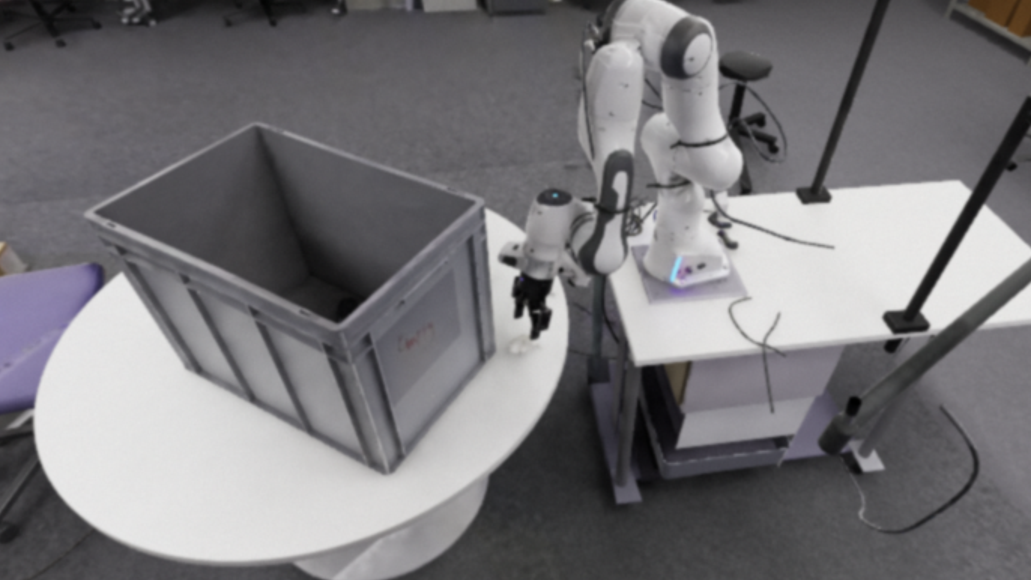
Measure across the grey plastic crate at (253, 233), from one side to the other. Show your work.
Actual size: about 58.4 cm
Edges: (231, 391), (357, 156)
Size in pixels = sqrt((357 - 231)^2 + (391 - 156)^2) = 267 px
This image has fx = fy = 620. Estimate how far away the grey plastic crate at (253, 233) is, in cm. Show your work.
Distance from the camera = focal length * actual size / size in pixels = 620 * 58.4 / 267 = 135.6 cm
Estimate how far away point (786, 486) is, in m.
2.04
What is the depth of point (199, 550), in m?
1.11
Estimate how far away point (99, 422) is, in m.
1.29
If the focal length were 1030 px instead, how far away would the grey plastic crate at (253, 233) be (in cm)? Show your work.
Distance from the camera = focal length * actual size / size in pixels = 1030 * 58.4 / 267 = 225.3 cm
